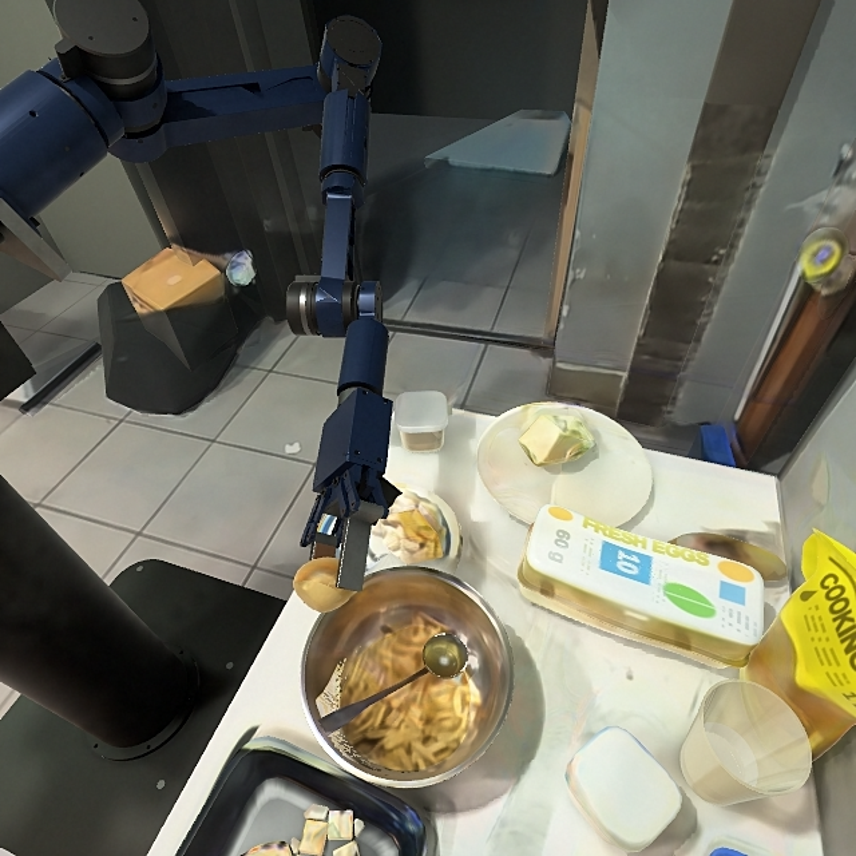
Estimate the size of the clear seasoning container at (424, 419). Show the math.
True span ≈ 9.7 cm
Edge pixels: (423, 390), (423, 451)
Span in pixels = 451 - 390 = 61 px
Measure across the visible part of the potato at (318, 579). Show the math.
True span ≈ 4.3 cm
Edge pixels: (309, 561), (333, 609)
Span in pixels = sqrt((333 - 309)^2 + (609 - 561)^2) = 54 px
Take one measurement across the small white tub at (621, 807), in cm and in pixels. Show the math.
True span ≈ 8.9 cm
Edge pixels: (588, 823), (653, 757)
Span in pixels = sqrt((653 - 588)^2 + (823 - 757)^2) = 93 px
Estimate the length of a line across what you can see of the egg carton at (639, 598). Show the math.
True span ≈ 11.5 cm
Edge pixels: (627, 637), (659, 541)
Span in pixels = sqrt((659 - 627)^2 + (637 - 541)^2) = 101 px
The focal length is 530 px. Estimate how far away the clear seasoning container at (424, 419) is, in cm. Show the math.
Distance = focal length * true span / span in pixels = 530 * 9.7 / 61 = 84.3 cm
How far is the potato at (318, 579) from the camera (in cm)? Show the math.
Distance = focal length * true span / span in pixels = 530 * 4.3 / 54 = 42.2 cm
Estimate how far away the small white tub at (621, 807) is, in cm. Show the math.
Distance = focal length * true span / span in pixels = 530 * 8.9 / 93 = 50.7 cm
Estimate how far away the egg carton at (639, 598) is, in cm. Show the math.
Distance = focal length * true span / span in pixels = 530 * 11.5 / 101 = 60.3 cm
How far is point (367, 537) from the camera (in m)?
0.449
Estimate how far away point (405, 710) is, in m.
0.569
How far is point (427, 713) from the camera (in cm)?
56.6
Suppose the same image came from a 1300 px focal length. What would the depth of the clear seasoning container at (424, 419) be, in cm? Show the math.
Distance = focal length * true span / span in pixels = 1300 * 9.7 / 61 = 206.7 cm
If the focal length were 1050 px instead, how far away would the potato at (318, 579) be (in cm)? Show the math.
Distance = focal length * true span / span in pixels = 1050 * 4.3 / 54 = 83.6 cm
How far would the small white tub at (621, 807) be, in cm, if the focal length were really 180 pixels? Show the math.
Distance = focal length * true span / span in pixels = 180 * 8.9 / 93 = 17.2 cm
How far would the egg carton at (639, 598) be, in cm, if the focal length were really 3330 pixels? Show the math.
Distance = focal length * true span / span in pixels = 3330 * 11.5 / 101 = 379.2 cm
